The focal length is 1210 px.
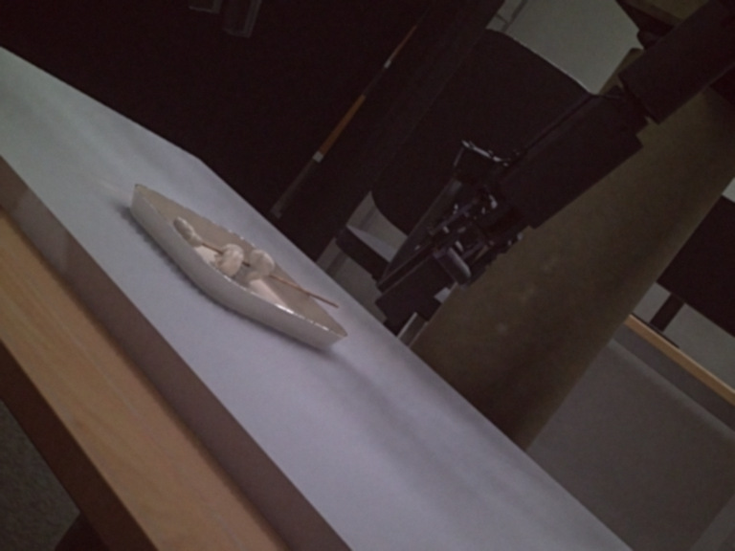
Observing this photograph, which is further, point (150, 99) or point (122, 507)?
point (150, 99)

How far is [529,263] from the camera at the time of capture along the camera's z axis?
3.751 ft

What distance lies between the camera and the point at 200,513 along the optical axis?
518mm

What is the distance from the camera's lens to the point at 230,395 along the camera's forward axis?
0.618 metres

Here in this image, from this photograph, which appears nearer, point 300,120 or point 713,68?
point 713,68

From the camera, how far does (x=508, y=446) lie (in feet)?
3.379

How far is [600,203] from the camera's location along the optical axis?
1127 mm

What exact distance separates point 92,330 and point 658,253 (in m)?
0.659

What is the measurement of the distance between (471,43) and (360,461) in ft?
5.909

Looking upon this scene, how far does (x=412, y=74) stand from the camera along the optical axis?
232.8 cm

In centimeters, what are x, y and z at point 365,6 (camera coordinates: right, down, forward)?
(-0.5, -53.0, 237.6)

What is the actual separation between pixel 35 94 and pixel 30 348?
550mm

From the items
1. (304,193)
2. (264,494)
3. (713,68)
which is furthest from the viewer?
(304,193)

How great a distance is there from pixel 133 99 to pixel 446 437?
1.495 m

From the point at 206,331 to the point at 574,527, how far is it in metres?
0.353

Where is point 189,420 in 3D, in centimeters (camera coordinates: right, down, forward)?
(-8.9, 7.3, 60.6)

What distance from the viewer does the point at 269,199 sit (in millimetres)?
2517

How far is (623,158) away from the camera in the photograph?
81.9 centimetres

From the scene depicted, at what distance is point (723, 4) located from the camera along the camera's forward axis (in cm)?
83.4

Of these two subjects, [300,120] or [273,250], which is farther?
[300,120]

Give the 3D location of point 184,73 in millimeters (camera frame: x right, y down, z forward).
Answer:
(-342, -378, 2256)

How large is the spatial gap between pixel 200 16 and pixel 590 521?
1.494 meters

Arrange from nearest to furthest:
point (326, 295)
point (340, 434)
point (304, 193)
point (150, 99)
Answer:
point (340, 434)
point (326, 295)
point (150, 99)
point (304, 193)
